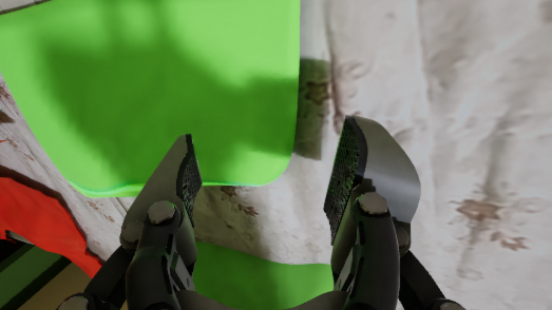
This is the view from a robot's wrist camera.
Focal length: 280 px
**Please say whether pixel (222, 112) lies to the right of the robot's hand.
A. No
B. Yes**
A.

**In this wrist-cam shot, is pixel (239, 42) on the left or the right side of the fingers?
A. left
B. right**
A.

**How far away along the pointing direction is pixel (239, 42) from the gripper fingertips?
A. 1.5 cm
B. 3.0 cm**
B.

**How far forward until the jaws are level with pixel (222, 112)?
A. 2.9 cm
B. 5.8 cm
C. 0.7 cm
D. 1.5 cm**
A.

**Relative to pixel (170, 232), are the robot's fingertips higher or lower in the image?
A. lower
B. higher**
B.

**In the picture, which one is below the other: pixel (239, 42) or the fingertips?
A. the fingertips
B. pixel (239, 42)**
A.

